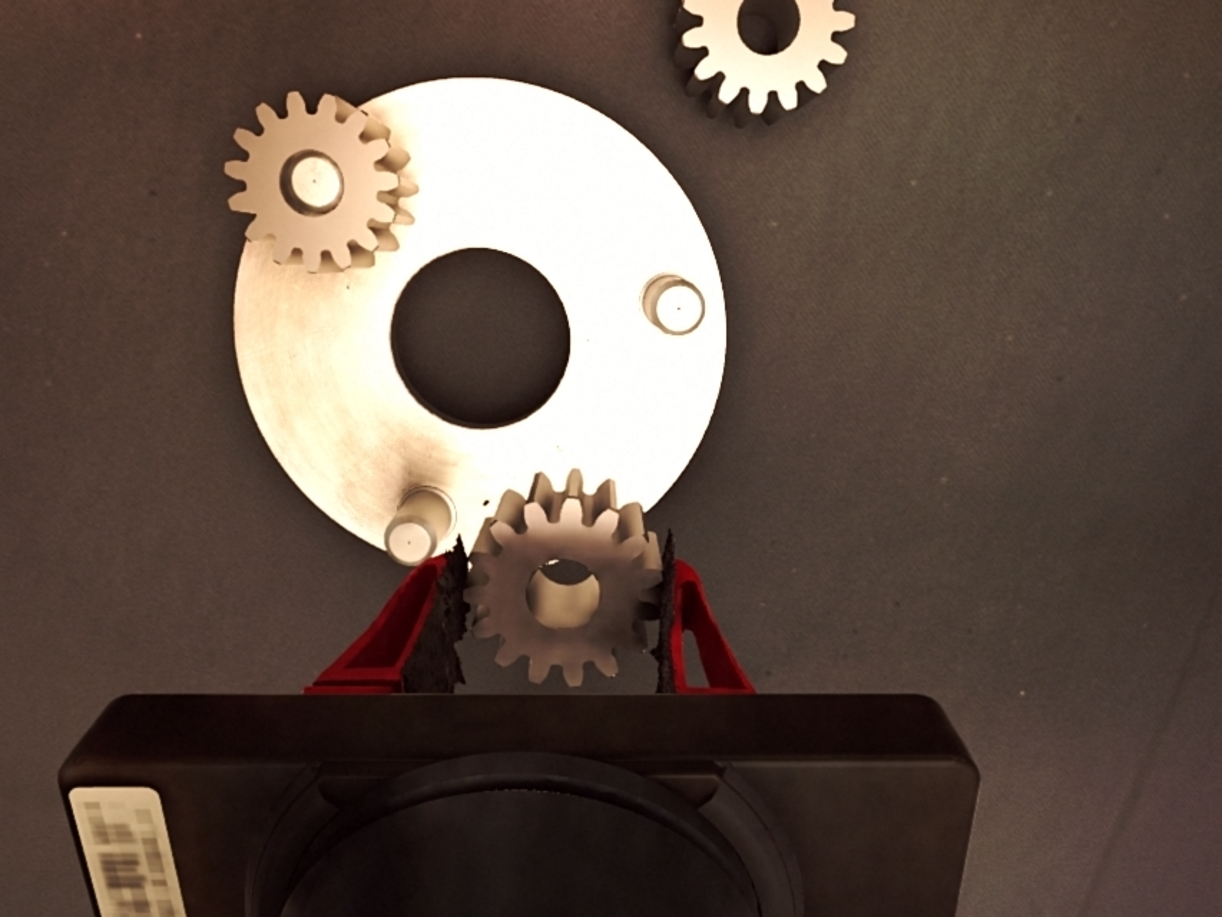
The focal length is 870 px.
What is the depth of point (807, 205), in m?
0.24
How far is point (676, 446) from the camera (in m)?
0.25
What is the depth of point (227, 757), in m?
0.10
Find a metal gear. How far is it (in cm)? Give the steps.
Position in the image: (613, 558)
Opposite edges: (554, 664), (575, 467)
Span in pixels = sqrt((575 - 554)^2 + (664 - 467)^2) = 198 px
Physical span: about 4.3 cm
Distance = focal length * physical span / span in pixels = 870 * 4.3 / 198 = 18.9 cm
